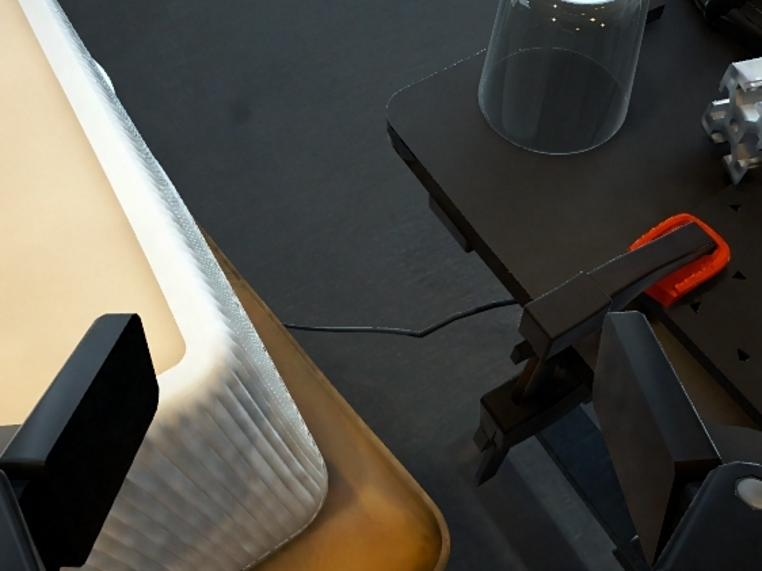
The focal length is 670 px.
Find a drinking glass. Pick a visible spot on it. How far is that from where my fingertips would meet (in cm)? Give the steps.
Where the fingertips would meet: pixel (378, 312), depth ~ 13.6 cm
Drinking glass: pixel (575, 34), depth ~ 27.4 cm
Ahead = object depth - fingertip depth = 27.4 - 13.6 = 13.8 cm
Right of the fingertips ~ 7.4 cm
Down from the fingertips ~ -10.2 cm
Distance = sqrt(ahead**2 + right**2 + down**2) = sqrt(13.8**2 + 7.4**2 + (-10.2)**2) = 18.7 cm
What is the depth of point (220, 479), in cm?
24.0
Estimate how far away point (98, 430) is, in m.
0.104
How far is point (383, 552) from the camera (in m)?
0.312
